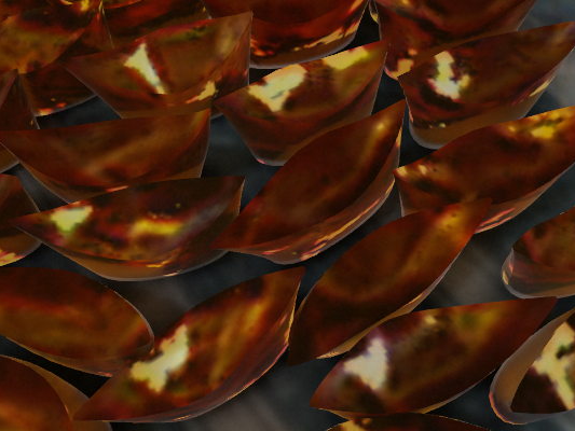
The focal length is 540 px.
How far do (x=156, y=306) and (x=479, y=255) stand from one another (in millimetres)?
97

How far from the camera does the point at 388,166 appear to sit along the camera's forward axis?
0.504 ft

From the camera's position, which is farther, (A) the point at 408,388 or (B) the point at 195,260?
(B) the point at 195,260

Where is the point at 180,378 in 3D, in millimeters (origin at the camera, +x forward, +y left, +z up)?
(133, 26, -40)

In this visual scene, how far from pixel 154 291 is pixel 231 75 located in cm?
7.2

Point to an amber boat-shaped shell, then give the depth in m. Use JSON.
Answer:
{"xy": [206, 349], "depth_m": 0.134}

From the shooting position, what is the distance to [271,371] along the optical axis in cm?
15.3

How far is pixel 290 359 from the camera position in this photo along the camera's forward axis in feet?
0.40

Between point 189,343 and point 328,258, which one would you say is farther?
point 328,258

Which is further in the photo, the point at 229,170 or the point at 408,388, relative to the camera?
the point at 229,170

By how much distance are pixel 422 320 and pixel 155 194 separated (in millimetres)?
80

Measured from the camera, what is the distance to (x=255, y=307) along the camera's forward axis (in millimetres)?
136

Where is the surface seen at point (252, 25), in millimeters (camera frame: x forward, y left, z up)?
(173, 11, 61)

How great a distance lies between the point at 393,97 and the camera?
0.607 feet

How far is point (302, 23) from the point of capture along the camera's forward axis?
17.3cm

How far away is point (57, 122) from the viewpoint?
19.0 cm

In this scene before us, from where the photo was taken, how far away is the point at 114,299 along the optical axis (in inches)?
5.48

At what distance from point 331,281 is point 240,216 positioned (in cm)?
2.9
